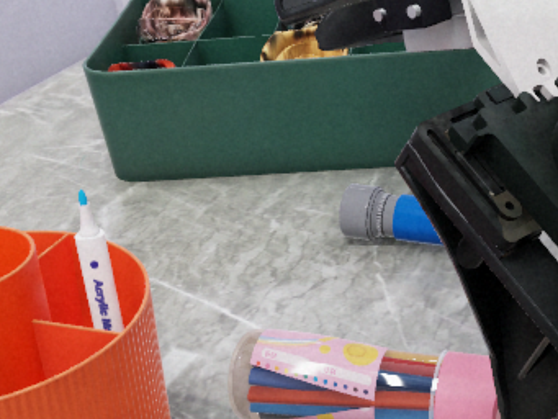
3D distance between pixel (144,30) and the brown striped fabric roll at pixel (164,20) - 0.025 meters.
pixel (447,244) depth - 0.389 meters.
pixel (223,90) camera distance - 0.798 meters.
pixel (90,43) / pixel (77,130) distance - 0.206 meters.
